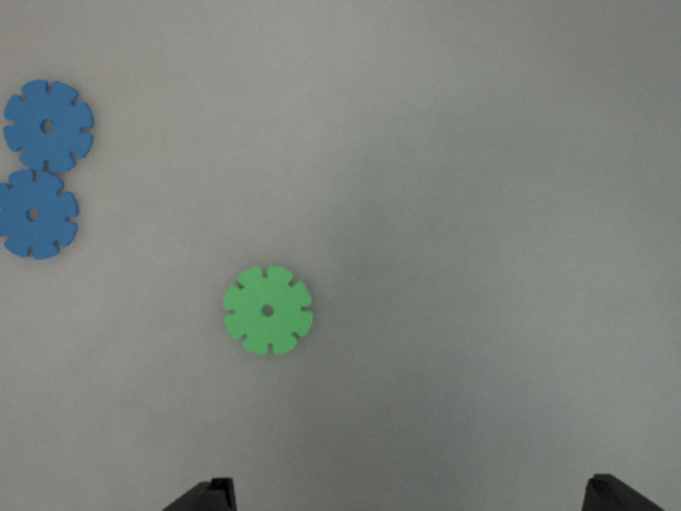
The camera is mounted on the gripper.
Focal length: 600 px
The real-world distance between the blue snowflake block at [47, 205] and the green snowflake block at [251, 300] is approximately 8.2 cm.
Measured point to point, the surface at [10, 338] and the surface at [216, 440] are 8.7 cm apart.
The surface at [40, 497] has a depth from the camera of 24.3 cm.
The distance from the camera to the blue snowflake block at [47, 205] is 22.6 cm.
